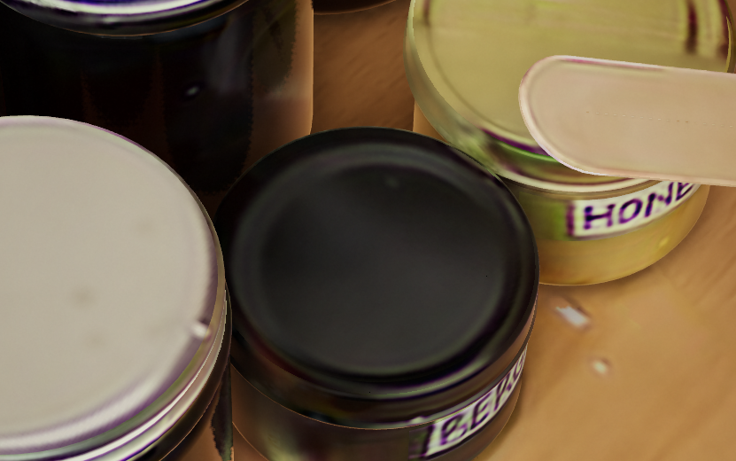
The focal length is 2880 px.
What distance separates the wooden spatula at pixel (595,99) from the camera?
(A) 53.4 cm
(B) 26.8 cm
(C) 106.1 cm
A

Quick one: depth of the point at (58,302)?
(A) 30.2 cm
(B) 50.3 cm
(C) 83.8 cm
B

Judge whether the point at (48,308) lies more than 20 cm away from the camera.
(A) No
(B) Yes
B

For this image, determine the depth of the point at (149,408).
(A) 34.9 cm
(B) 49.1 cm
B

What's the z-distance of the point at (94,217) from the camera?
(A) 23.8 cm
(B) 11.0 cm
(C) 51.4 cm
(D) 110.8 cm
C

Say whether the point at (169,317) is located less than 100 cm from the camera that shot this.
(A) No
(B) Yes
B

Depth estimate for the point at (14,449), please.
(A) 22.8 cm
(B) 48.6 cm
B

i need the depth for the point at (363,424)
(A) 28.4 cm
(B) 7.3 cm
(C) 56.1 cm
(D) 14.4 cm
C

